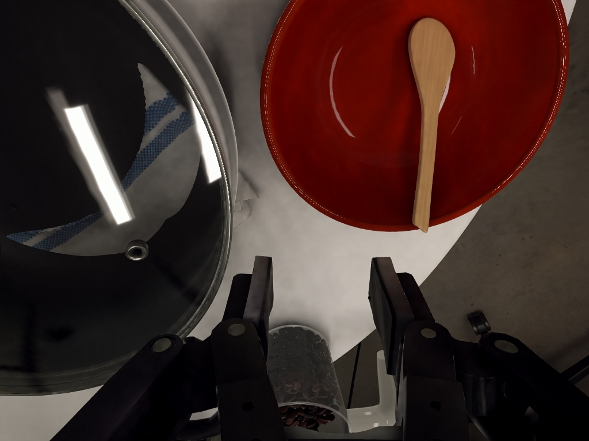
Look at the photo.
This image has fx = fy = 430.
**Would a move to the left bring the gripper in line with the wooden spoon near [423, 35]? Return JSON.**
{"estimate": false}

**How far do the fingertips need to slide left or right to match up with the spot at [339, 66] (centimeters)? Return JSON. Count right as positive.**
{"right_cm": 1.8}

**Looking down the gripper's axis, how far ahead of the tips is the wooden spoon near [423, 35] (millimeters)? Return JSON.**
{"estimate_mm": 139}

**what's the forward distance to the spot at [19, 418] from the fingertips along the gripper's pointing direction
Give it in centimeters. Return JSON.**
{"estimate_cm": 16.4}

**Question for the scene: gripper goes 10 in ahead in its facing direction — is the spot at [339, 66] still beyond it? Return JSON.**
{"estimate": false}

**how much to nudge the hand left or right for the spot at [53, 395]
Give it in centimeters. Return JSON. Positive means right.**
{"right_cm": -23.9}

